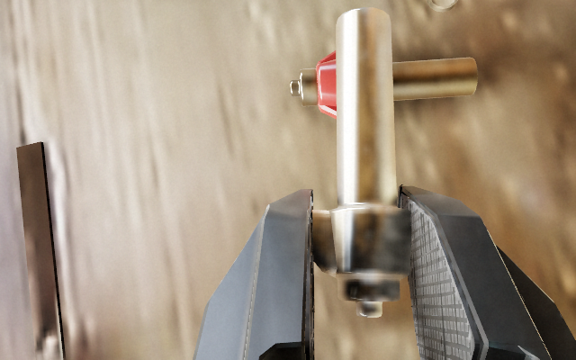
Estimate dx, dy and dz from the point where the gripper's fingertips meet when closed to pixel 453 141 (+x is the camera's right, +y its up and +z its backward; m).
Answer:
(0.033, 0.012, -0.040)

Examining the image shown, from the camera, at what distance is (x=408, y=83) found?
0.136 m

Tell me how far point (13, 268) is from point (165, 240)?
5.2 cm

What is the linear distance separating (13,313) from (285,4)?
5.26 inches

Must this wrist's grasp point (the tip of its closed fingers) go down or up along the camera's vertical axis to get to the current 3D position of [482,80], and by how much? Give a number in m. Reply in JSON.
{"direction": "up", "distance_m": 0.030}

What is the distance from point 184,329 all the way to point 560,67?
0.138m

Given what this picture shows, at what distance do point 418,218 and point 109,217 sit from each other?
4.20 inches

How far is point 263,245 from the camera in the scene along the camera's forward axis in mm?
72

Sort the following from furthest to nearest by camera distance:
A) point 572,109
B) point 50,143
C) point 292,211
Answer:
1. point 50,143
2. point 572,109
3. point 292,211

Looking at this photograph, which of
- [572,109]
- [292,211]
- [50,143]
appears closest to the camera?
[292,211]

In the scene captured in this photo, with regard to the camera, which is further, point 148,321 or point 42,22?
point 42,22

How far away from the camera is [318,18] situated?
0.517 ft

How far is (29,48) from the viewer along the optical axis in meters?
0.171

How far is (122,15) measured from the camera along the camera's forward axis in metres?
0.168

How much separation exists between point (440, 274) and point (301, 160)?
0.275 feet

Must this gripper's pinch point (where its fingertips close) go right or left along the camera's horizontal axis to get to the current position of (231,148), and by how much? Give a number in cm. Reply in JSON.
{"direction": "left", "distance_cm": 3.4}

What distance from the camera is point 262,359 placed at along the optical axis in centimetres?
5.4

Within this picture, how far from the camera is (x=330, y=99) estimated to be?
0.137m

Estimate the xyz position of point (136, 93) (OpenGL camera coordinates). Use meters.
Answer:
(-0.051, 0.029, -0.162)

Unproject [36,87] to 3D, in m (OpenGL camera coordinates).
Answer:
(-0.087, 0.032, -0.167)

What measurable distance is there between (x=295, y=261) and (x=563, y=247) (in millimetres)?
102

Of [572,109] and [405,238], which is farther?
[572,109]

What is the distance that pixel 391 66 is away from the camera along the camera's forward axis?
3.98 inches

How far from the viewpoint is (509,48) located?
0.147 m

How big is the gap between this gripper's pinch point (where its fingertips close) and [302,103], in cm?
4.3

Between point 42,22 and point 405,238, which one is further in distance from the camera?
point 42,22

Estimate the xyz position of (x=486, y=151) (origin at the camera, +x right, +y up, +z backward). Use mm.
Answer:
(59, 8, -143)
